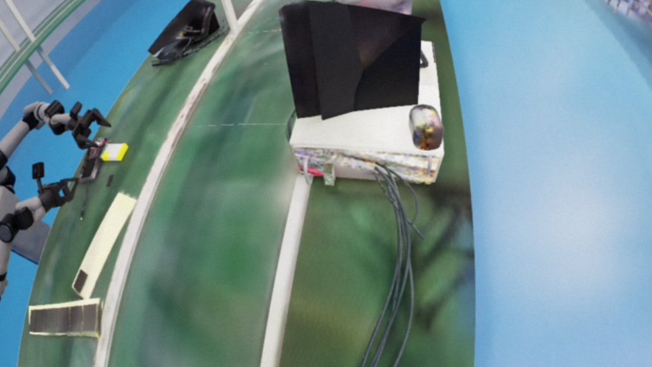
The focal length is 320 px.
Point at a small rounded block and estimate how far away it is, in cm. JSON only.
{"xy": [419, 119], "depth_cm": 59.3}
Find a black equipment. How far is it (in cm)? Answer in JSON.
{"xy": [165, 46], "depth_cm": 99.7}
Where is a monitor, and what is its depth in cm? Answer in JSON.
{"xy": [361, 65], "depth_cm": 59.5}
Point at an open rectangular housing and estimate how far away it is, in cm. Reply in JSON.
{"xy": [91, 155], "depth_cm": 81.9}
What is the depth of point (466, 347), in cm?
55.6
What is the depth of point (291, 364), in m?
0.556
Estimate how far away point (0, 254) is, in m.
0.461
